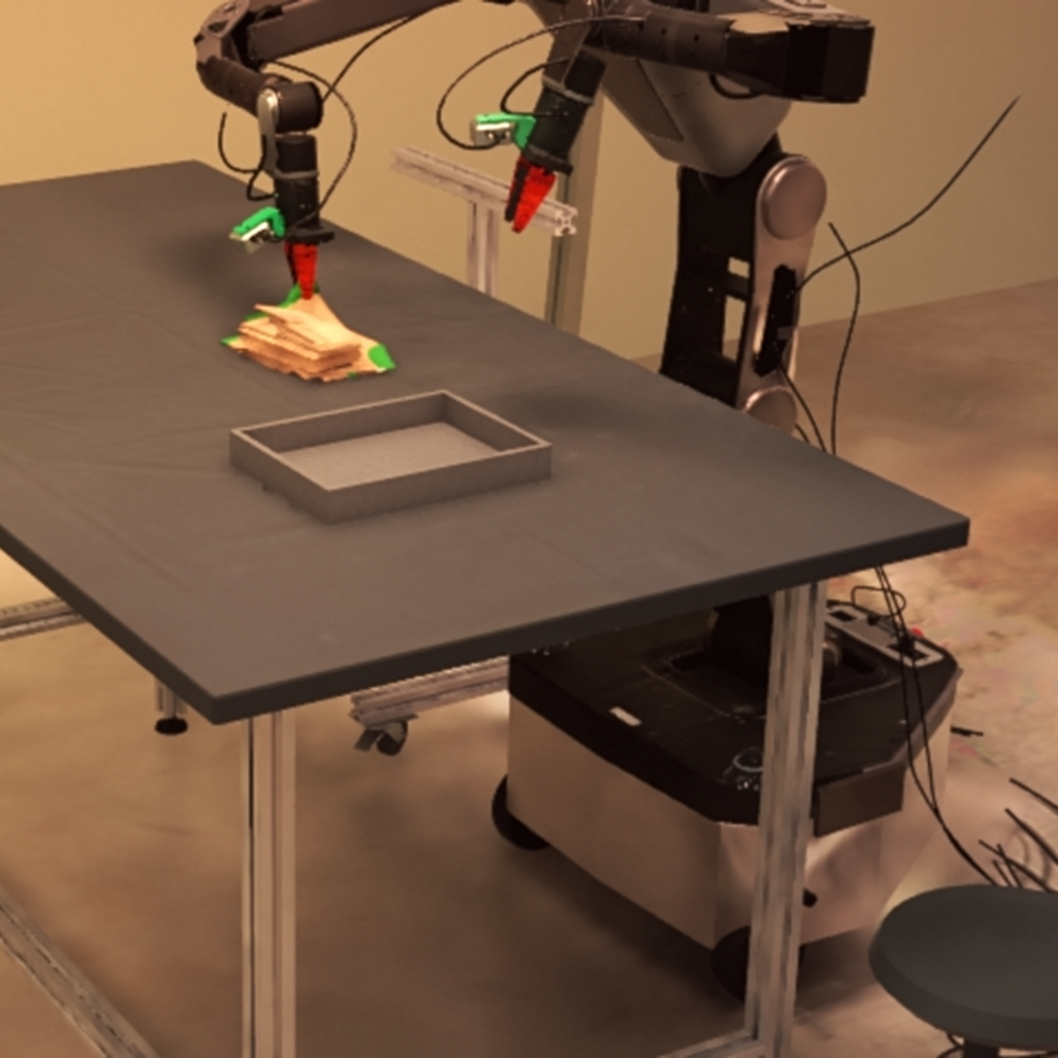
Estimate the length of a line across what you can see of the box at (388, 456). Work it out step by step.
Real size ~ 30.0 cm
Edges: (258, 481), (524, 431)
Size in pixels = sqrt((524 - 258)**2 + (481 - 431)**2) = 271 px
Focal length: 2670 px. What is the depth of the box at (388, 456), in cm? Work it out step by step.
Distance from the camera = focal length * real size / size in pixels = 2670 * 30.0 / 271 = 295.6 cm
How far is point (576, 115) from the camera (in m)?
2.94
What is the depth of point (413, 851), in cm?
402.7
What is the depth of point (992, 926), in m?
2.89
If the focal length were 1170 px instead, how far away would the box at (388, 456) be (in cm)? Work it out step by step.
Distance from the camera = focal length * real size / size in pixels = 1170 * 30.0 / 271 = 129.5 cm
